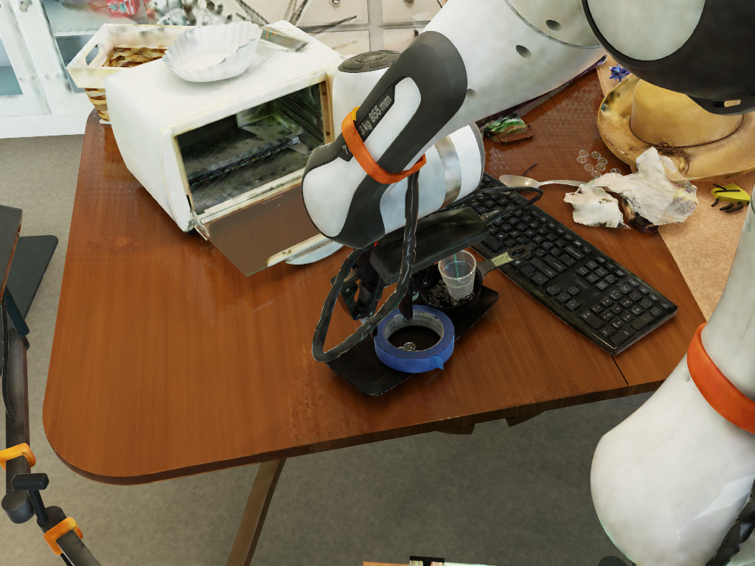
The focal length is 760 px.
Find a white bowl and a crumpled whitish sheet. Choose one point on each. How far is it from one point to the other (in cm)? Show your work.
White bowl: at (201, 60), depth ≈ 125.7 cm
Crumpled whitish sheet: at (665, 200), depth ≈ 121.0 cm
Offset in the image plane ≈ 78.8 cm
Depth offset = 125.7 − 121.0 = 4.7 cm
Straight-line distance = √(offset in the image plane² + depth offset²) = √(78.8² + 4.7²) = 78.9 cm
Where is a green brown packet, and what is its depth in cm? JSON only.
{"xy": [498, 133], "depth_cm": 141.7}
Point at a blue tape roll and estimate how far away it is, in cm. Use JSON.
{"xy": [430, 320], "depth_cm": 104.0}
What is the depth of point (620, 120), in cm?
140.6
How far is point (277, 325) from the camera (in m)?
1.09
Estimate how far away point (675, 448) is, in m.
0.45
